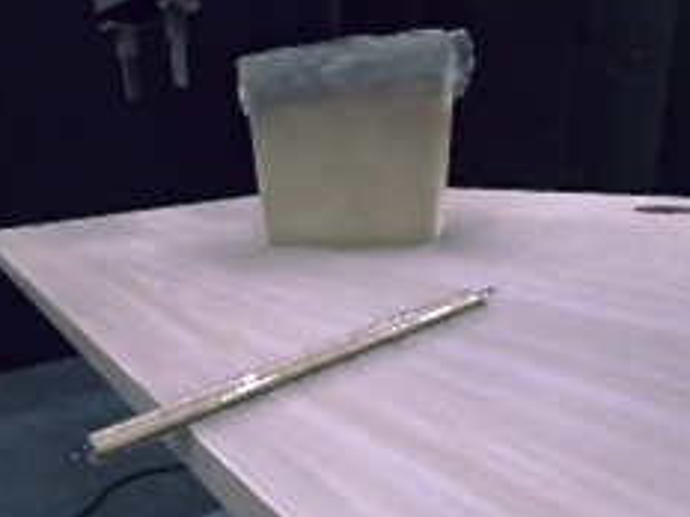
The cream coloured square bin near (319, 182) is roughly 5.8 inches across.
